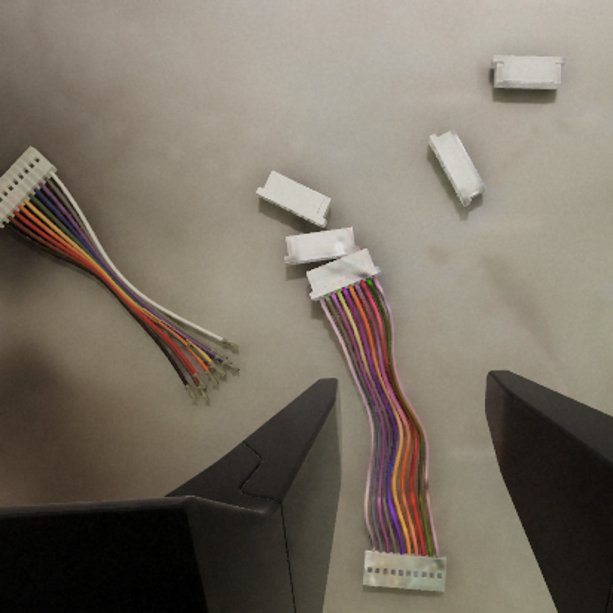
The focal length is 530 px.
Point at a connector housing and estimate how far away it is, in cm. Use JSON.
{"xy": [518, 75], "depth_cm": 16.5}
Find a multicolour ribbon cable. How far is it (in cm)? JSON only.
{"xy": [12, 197], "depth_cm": 16.7}
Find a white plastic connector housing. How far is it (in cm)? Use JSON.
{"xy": [310, 206], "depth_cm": 16.5}
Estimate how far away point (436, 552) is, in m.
0.168
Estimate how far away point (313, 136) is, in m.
0.170
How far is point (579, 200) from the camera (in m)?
0.170
